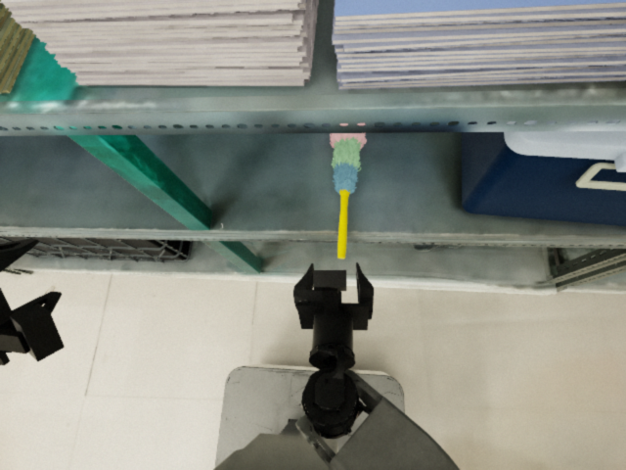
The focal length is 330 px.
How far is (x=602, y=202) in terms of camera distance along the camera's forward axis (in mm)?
591

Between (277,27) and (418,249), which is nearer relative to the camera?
(277,27)

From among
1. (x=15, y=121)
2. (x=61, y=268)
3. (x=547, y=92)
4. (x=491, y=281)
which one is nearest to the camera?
(x=547, y=92)

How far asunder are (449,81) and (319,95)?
0.423ft

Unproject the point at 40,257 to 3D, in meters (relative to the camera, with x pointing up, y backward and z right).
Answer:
(-0.086, -1.294, -1.063)

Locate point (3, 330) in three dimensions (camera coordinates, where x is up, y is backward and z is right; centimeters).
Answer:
(-8.5, -29.5, -27.5)

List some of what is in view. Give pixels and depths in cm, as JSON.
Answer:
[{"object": "multicoloured feather duster", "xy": [350, 151], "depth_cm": 74.6}]

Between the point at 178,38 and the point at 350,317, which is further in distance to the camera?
the point at 350,317

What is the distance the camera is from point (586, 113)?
12.61 inches

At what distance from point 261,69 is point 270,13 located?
0.194 feet

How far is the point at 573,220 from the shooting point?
68.5 cm

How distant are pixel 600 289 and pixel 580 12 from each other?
3.607 ft

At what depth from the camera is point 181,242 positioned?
116.7 centimetres

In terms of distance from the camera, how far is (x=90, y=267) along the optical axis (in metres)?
1.260

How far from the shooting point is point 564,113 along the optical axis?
0.322 metres

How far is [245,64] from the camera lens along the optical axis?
0.325 metres

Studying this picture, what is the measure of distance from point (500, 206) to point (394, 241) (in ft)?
0.720

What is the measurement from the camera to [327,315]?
464 millimetres
